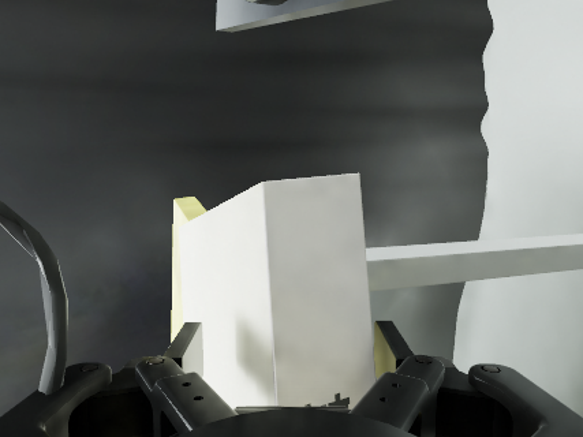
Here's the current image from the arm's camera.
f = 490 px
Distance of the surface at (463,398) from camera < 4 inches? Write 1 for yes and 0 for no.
0
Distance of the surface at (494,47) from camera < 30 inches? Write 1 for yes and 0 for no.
0
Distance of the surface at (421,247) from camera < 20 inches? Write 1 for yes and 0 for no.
0
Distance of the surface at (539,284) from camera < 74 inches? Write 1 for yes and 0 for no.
1
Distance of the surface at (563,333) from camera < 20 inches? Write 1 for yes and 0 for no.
0
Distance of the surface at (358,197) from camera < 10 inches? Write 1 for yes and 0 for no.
1
